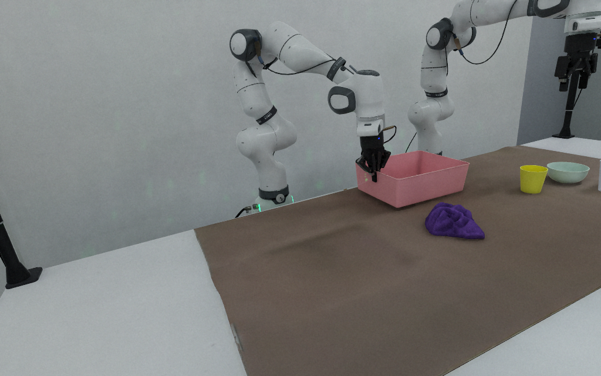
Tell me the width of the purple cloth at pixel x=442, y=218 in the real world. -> Roughly 13.7cm.
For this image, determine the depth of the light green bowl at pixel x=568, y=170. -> It's 124.1cm away.
